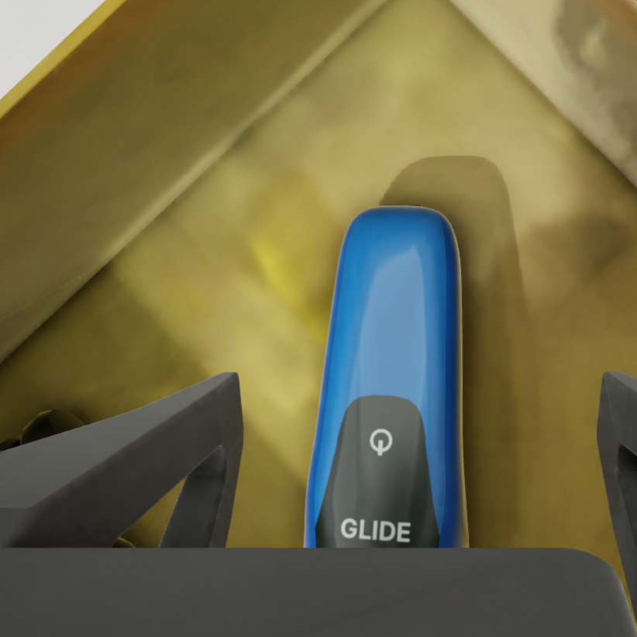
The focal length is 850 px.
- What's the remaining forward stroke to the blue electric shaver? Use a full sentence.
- The along-axis distance from the fingertips to the blue electric shaver works out to 8.7 centimetres.
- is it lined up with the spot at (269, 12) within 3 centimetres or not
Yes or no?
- No.
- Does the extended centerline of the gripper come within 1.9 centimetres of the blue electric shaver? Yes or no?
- No.
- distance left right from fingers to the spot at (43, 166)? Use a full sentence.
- The left-right offset of the spot at (43, 166) with respect to the end effector is 9.5 centimetres to the left.
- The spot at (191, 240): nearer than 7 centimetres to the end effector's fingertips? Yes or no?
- No.
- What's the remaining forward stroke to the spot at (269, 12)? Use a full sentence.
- To be level with the spot at (269, 12), the gripper must still advance 12.0 centimetres.
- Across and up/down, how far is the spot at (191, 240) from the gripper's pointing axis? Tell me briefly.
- Go 7.8 centimetres to the left and 2.7 centimetres down.
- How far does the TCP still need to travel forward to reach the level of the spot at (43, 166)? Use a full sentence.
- Projected onto the approach axis, the distance from the fingertips to the spot at (43, 166) comes to 7.9 centimetres.
